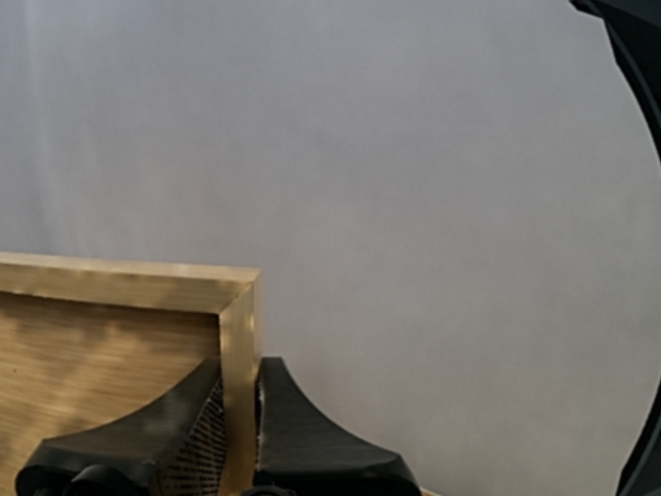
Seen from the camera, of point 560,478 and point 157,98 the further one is point 157,98.
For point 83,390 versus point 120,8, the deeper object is point 120,8.
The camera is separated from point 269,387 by 9.1 centimetres.
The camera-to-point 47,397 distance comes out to 11.5 centimetres.
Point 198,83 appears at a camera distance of 16.5 centimetres.
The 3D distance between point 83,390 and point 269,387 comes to 7.5 centimetres.
